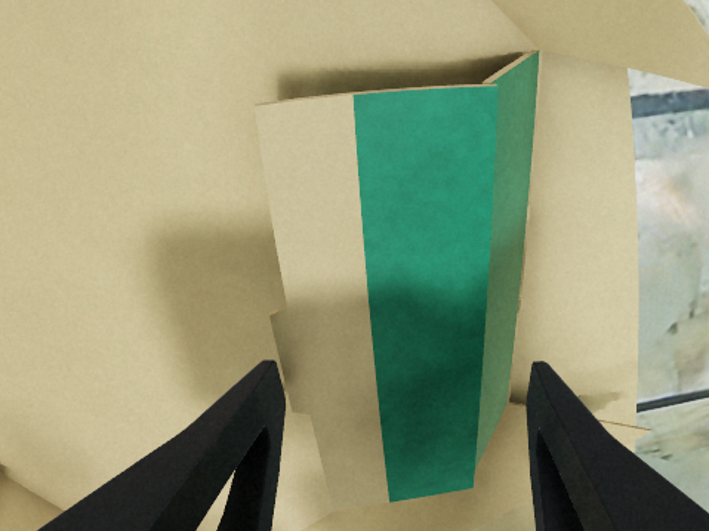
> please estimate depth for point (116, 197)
16.2 centimetres.
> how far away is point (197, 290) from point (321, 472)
9.5 centimetres.
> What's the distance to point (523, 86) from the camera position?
12.1 centimetres.
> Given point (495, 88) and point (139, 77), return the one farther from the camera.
Point (139, 77).
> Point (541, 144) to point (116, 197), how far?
12.1 centimetres.
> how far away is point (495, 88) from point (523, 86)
2.6 centimetres.
